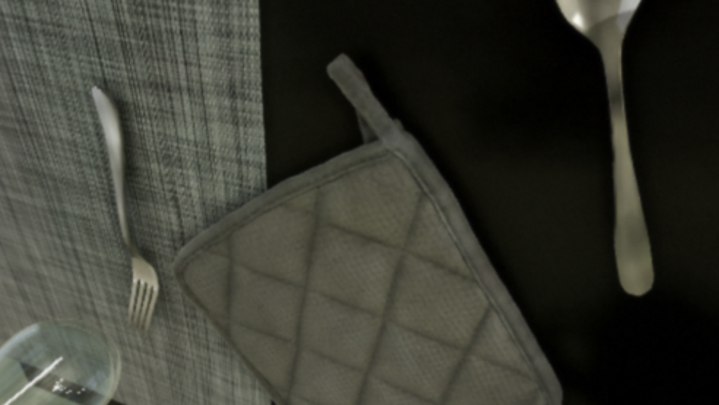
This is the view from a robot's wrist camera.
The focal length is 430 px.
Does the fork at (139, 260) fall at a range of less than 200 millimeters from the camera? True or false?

false

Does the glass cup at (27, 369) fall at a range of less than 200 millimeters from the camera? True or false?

false

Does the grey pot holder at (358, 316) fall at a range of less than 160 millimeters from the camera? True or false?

false

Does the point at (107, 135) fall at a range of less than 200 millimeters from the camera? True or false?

false

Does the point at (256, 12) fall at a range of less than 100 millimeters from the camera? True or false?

false

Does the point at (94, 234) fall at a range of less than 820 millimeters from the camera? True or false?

true

